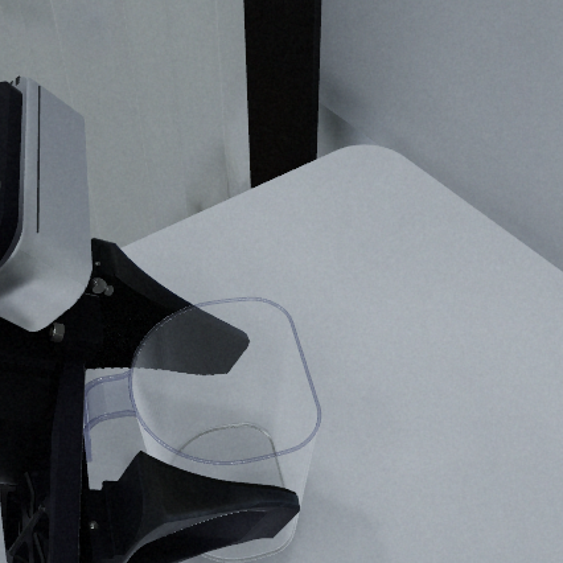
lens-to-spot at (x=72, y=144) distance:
233 mm
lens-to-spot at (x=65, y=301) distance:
202 mm
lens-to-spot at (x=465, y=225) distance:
500 mm
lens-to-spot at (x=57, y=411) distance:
245 mm
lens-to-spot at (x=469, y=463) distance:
386 mm
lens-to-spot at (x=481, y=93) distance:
471 mm
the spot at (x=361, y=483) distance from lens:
379 mm
